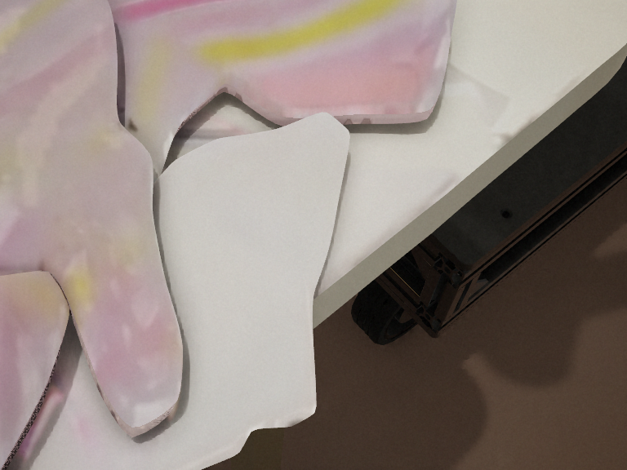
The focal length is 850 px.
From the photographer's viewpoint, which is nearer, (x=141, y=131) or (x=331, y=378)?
(x=141, y=131)

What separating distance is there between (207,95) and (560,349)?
87.2 centimetres

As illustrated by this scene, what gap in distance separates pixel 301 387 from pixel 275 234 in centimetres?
4.0

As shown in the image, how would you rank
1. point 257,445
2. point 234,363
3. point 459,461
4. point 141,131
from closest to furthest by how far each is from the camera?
point 234,363
point 141,131
point 257,445
point 459,461

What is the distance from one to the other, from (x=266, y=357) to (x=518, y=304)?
890mm

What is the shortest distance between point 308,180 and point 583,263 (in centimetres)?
93.2

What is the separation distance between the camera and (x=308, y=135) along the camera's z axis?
0.224 meters

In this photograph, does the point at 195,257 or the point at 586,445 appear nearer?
the point at 195,257

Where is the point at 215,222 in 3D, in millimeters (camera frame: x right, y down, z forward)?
(-25, -3, 215)

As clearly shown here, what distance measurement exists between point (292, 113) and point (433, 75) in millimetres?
40

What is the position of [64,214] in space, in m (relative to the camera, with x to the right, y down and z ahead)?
(-0.057, -0.005, 0.194)

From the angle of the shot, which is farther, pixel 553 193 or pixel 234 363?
pixel 553 193

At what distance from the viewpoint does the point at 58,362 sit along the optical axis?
7.74 inches

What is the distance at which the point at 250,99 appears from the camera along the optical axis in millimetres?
234

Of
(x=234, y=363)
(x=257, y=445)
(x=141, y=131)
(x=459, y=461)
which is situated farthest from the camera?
(x=459, y=461)

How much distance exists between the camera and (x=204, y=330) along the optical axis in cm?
20.2

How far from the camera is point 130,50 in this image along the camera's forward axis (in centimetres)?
23.4

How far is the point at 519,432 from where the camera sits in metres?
0.966

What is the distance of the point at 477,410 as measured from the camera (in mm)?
977

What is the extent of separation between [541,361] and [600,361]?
72 millimetres

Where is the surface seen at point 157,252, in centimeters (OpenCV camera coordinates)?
(-3.7, 0.4, 19.9)

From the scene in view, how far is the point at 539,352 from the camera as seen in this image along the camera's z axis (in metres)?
1.018

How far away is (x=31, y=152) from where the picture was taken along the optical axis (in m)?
0.198
